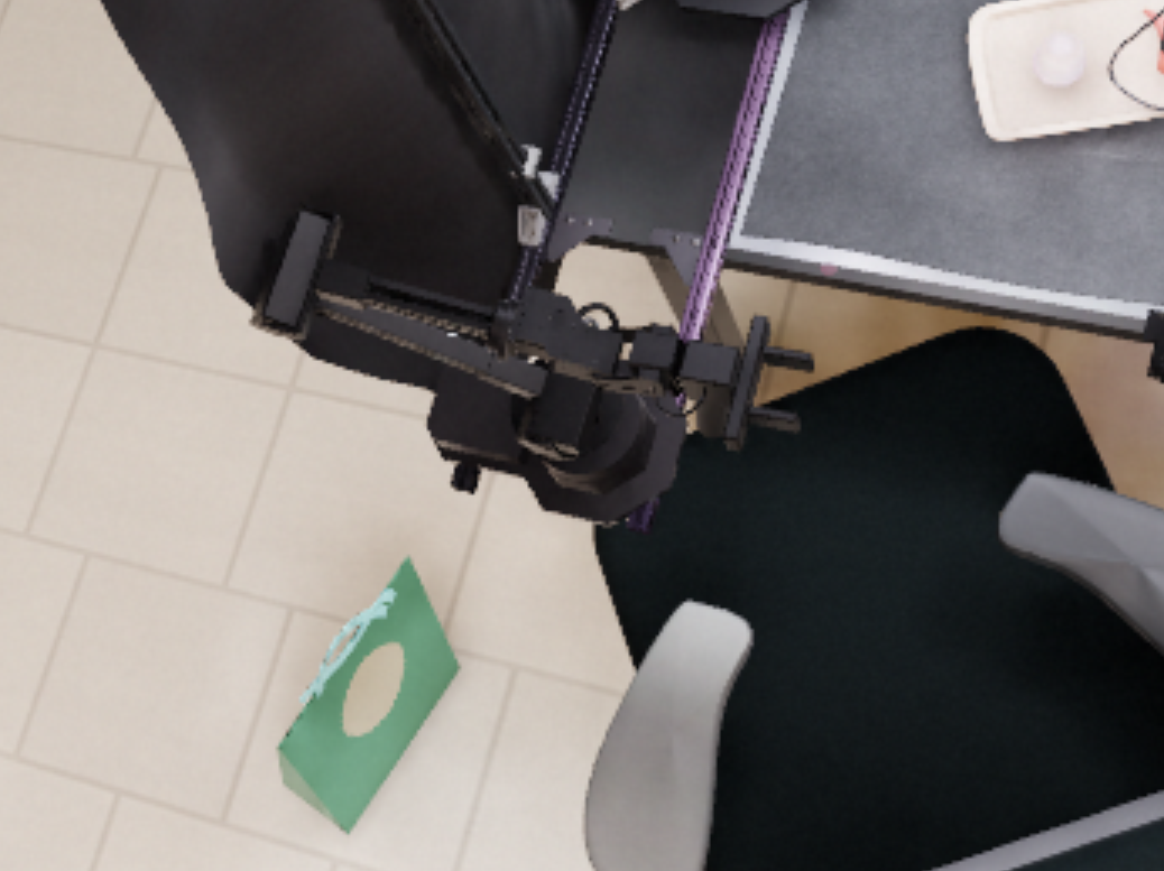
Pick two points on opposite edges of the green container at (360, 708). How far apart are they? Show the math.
True size: about 30.7 cm
Opposite edges: (302, 796), (430, 605)
Size in pixels = sqrt((430 - 302)^2 + (796 - 605)^2) = 230 px
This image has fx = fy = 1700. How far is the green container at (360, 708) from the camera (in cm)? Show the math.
Depth = focal length * true size / size in pixels = 1700 * 30.7 / 230 = 226.9 cm
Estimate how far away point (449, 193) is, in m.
1.478
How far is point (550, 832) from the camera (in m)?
2.227
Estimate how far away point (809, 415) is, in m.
1.740
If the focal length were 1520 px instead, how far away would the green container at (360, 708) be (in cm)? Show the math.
Depth = focal length * true size / size in pixels = 1520 * 30.7 / 230 = 202.9 cm
